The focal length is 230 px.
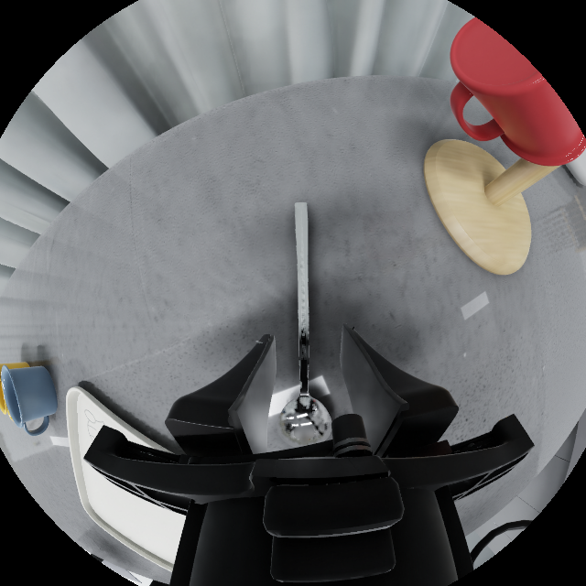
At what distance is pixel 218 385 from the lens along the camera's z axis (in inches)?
2.61

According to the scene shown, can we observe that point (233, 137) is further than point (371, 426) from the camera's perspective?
Yes

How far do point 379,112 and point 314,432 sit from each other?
294 millimetres

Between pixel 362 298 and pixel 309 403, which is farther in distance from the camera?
pixel 362 298

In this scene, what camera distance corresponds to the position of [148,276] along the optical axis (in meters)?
0.16

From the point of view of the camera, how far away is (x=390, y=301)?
0.15m

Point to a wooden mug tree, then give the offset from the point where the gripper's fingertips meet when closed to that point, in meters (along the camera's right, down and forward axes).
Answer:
[467,185], offset (0.151, -0.125, 0.028)

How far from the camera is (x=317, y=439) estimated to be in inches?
5.23

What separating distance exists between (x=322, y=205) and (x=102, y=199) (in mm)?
239

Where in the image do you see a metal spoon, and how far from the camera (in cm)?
[300,412], 12.8 cm

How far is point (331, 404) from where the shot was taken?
0.14 m

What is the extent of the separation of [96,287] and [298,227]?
198 mm

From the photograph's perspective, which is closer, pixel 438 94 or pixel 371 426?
pixel 371 426

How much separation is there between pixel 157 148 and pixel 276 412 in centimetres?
27.4

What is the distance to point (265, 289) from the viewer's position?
15.6 cm

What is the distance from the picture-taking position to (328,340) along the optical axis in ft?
0.49

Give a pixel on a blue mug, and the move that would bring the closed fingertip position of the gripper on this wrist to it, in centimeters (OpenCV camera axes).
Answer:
(48, 376), offset (-30.9, 7.6, 2.9)

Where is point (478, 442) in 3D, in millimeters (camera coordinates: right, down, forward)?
(68, 55, 51)

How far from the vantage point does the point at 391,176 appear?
0.16 metres

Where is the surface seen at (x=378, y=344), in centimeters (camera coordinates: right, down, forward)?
(6.0, 3.6, 14.8)
